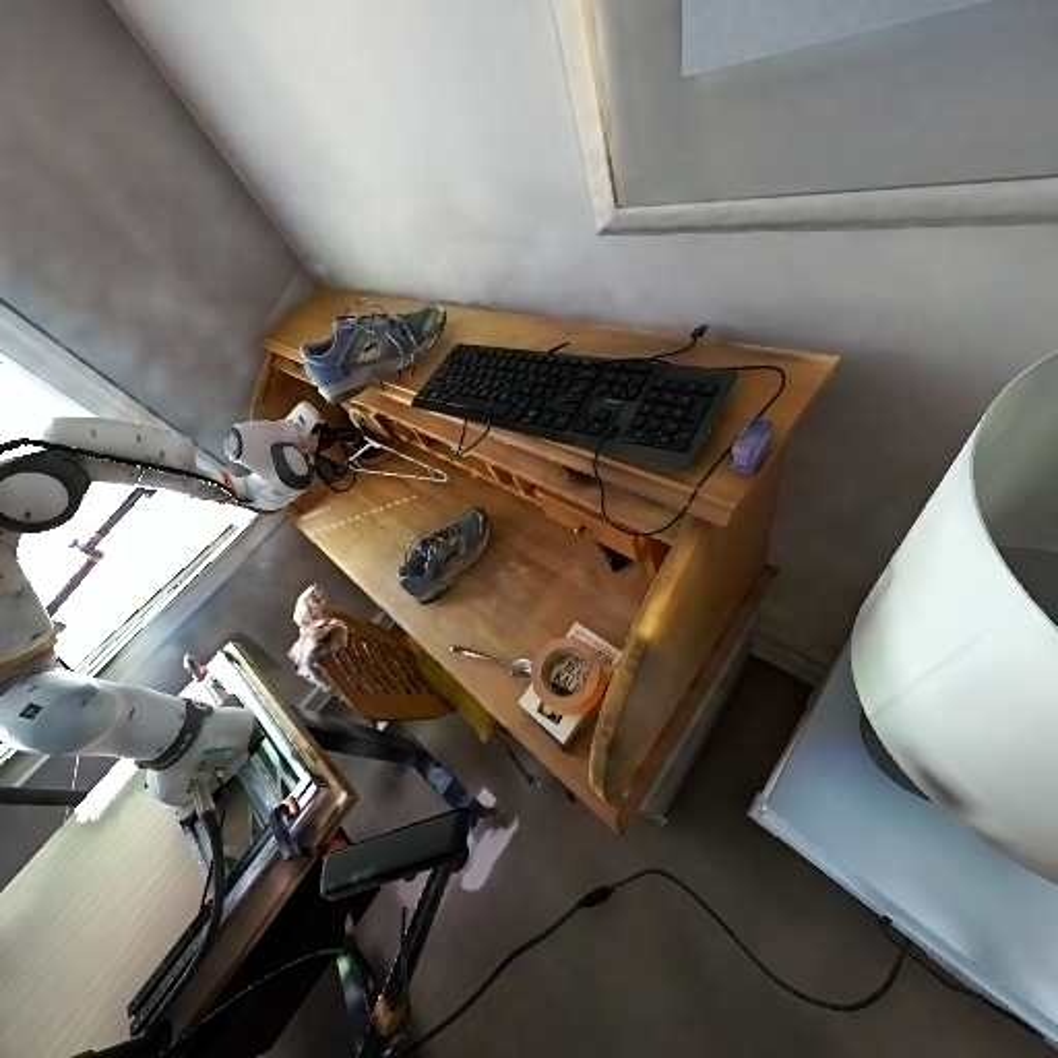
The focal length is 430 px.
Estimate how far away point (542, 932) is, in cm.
117.3
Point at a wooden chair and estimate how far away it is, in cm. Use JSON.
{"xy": [395, 697], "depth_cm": 100.8}
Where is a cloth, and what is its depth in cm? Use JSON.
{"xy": [315, 633], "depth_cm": 94.7}
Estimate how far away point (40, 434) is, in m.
0.64
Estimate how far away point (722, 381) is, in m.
0.47
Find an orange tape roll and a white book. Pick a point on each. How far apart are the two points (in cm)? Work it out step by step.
Orange tape roll: pixel (544, 664), depth ≈ 73.1 cm
White book: pixel (565, 726), depth ≈ 70.8 cm
Offset in the image plane ≈ 10.0 cm
Depth offset = 73.1 − 70.8 = 2.3 cm
Straight-line distance = √(offset in the image plane² + depth offset²) = √(10.0² + 2.3²) = 10.3 cm
